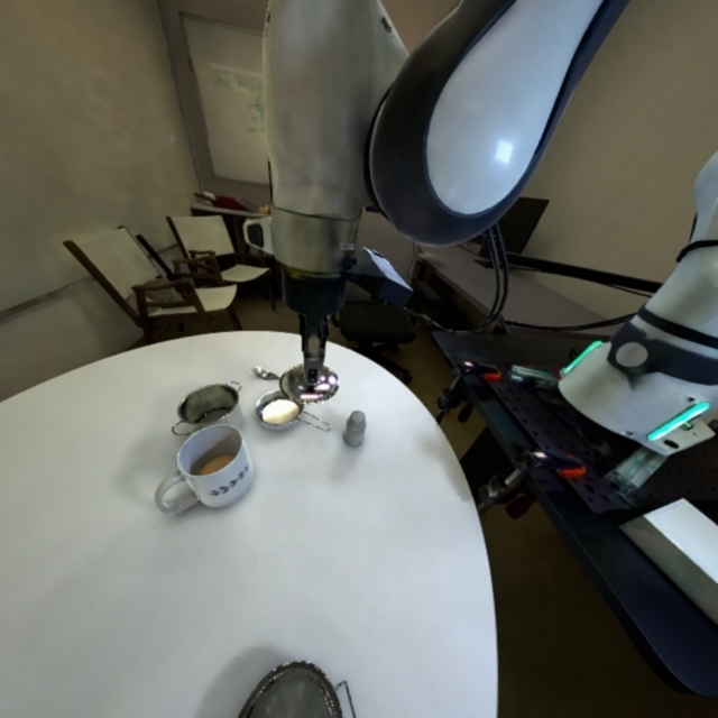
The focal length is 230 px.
If you measured straight from the white mug located at (221, 444) to the steel pot located at (208, 408) with a ruler, what would you get in inches? Number only.
=> 5.2
If you measured straight from the armchair located at (255, 275) to the spot at (444, 181) with a ruler, what would you get in inches? Number only.
=> 85.9
If you measured straight from the steel lid located at (288, 383) to the white box located at (679, 551) with a ruler, what would you get in inches? Number only.
=> 19.6
